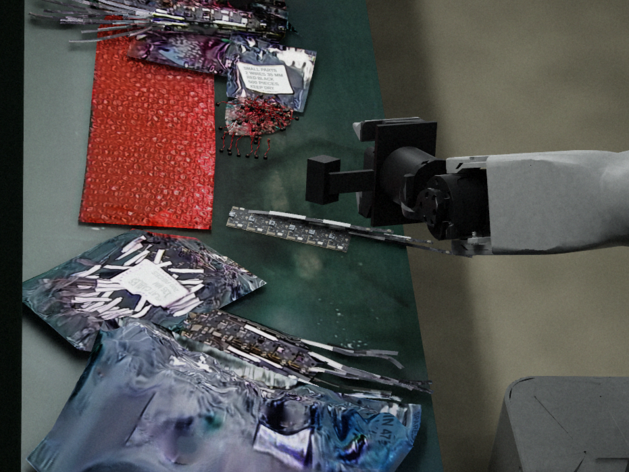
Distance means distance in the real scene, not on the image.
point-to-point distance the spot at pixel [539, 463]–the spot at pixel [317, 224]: 0.63 metres.
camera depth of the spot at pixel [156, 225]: 2.82 metres.
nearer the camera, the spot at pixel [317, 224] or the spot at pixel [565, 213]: The spot at pixel [565, 213].
